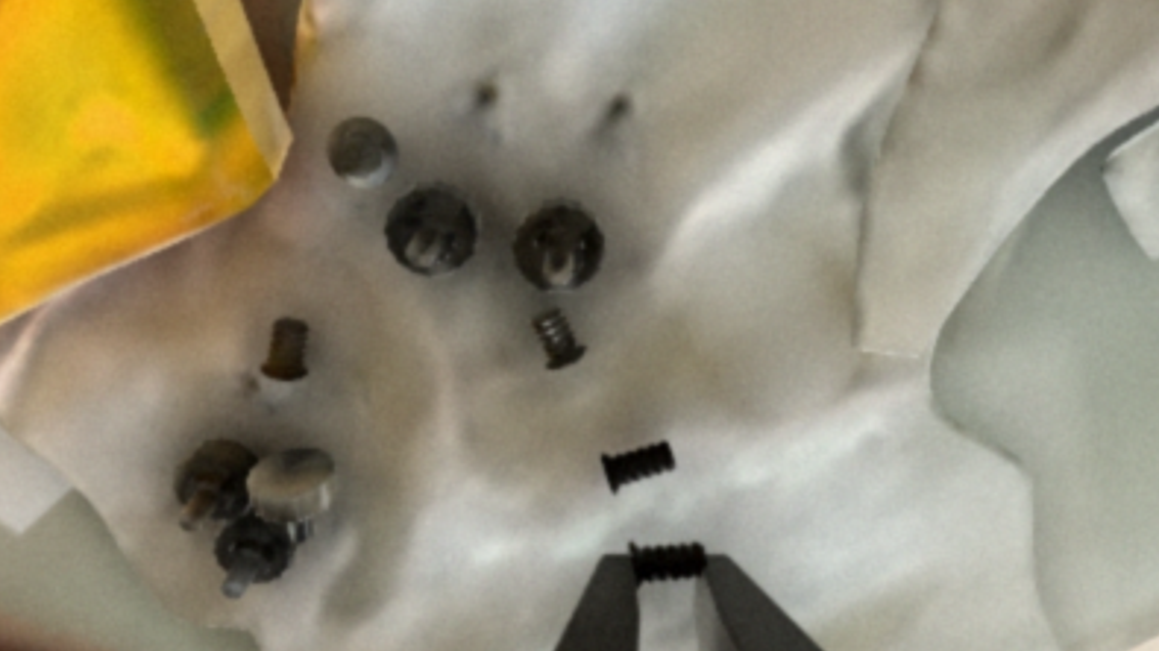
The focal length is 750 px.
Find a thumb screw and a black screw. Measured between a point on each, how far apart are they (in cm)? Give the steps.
Thumb screw: at (435, 238), depth ~ 8.9 cm
Black screw: at (696, 558), depth ~ 9.9 cm
Offset across the image ~ 5.3 cm
Depth offset = 9.9 - 8.9 = 1.0 cm
Distance = sqrt(offset across the image**2 + depth offset**2) = sqrt(5.3**2 + 1.0**2) = 5.4 cm
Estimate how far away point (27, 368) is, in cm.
10.5
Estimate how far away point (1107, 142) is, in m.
0.10
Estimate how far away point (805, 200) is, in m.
0.10
